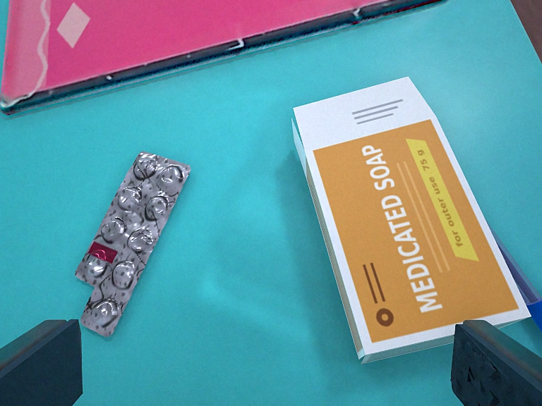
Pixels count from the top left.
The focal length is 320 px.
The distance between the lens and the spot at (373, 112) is 14 centimeters.
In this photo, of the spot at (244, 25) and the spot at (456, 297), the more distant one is the spot at (244, 25).
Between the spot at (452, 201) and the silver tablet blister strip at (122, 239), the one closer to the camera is the spot at (452, 201).
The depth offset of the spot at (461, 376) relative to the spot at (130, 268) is -9 centimeters.
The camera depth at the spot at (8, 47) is 22 centimeters.
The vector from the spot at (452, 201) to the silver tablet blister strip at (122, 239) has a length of 16 centimeters.
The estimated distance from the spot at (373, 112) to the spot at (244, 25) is 11 centimeters.
